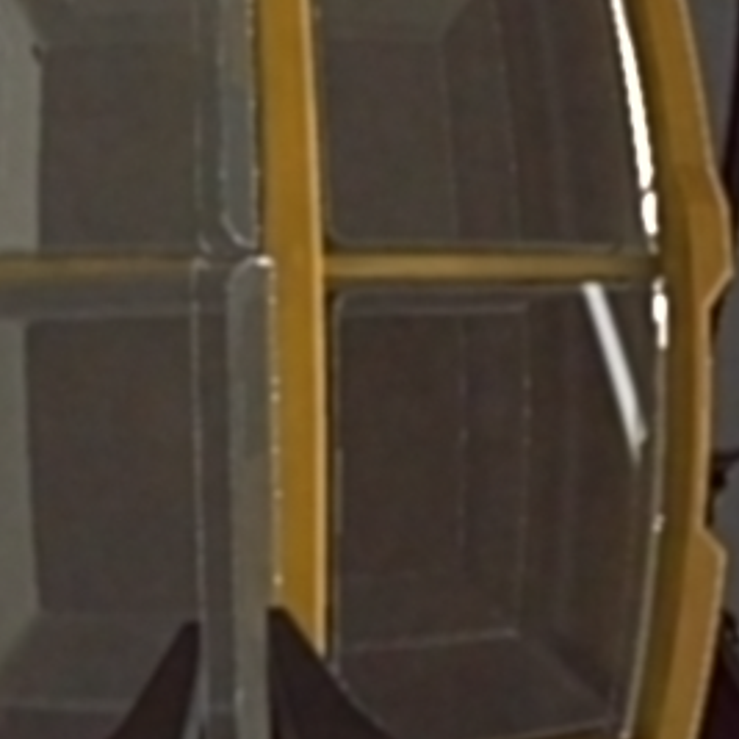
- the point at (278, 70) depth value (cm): 14.1
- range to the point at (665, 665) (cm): 16.1
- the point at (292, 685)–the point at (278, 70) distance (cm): 11.7
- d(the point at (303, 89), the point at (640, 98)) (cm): 8.6
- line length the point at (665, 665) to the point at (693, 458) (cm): 5.2
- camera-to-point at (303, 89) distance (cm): 14.2
